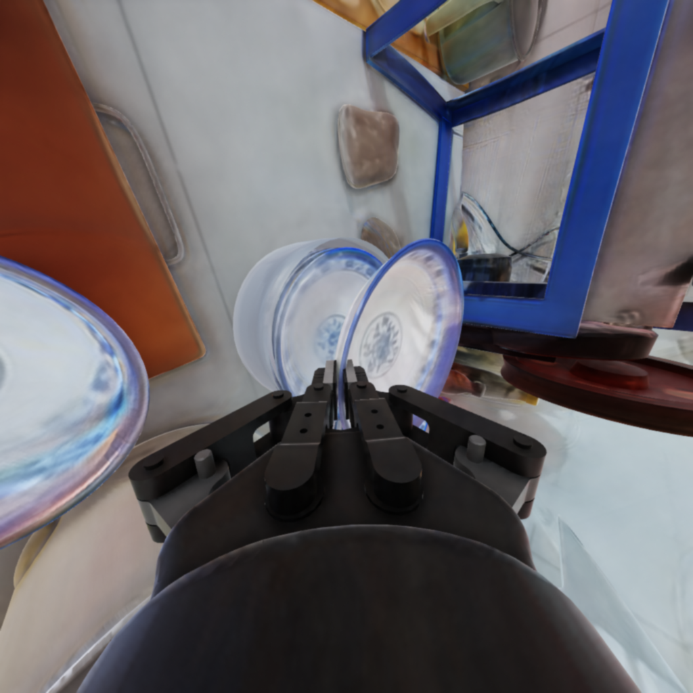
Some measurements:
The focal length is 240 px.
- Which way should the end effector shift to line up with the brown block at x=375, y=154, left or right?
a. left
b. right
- b
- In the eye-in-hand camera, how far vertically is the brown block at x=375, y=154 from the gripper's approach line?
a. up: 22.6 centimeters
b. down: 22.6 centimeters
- a
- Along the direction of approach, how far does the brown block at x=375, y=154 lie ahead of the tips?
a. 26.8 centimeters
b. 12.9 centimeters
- a
